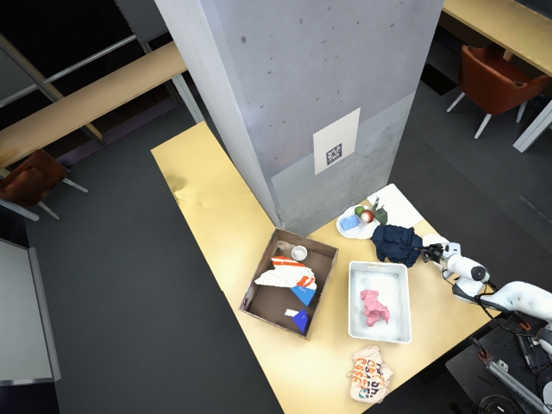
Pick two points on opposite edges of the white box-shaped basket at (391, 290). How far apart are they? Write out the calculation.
Actual span: about 40.2 cm
Edge pixels: (380, 263), (380, 340)
Apparent span = 340 - 263 = 77 px
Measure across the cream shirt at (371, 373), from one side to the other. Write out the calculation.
Actual span: about 20.1 cm
Edge pixels: (352, 373), (393, 375)
Apparent span = sqrt((393 - 352)^2 + (375 - 373)^2) = 41 px
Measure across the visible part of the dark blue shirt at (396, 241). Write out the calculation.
Actual span: about 20.6 cm
Edge pixels: (391, 262), (400, 226)
Apparent span = sqrt((400 - 391)^2 + (262 - 226)^2) = 37 px
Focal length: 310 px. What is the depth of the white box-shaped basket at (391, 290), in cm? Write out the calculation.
Depth = focal length * actual span / apparent span = 310 * 40.2 / 77 = 161.8 cm
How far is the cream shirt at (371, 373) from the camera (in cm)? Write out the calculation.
Depth = focal length * actual span / apparent span = 310 * 20.1 / 41 = 152.0 cm
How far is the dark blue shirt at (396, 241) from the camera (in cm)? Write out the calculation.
Depth = focal length * actual span / apparent span = 310 * 20.6 / 37 = 172.6 cm
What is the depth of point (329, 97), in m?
1.05
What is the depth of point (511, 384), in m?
1.43
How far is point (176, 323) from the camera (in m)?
2.58
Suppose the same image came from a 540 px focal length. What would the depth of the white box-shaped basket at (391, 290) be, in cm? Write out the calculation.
Depth = focal length * actual span / apparent span = 540 * 40.2 / 77 = 281.9 cm
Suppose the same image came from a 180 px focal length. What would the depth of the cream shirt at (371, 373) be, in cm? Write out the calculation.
Depth = focal length * actual span / apparent span = 180 * 20.1 / 41 = 88.2 cm
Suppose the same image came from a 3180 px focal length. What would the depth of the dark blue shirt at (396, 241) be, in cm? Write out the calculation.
Depth = focal length * actual span / apparent span = 3180 * 20.6 / 37 = 1770.5 cm
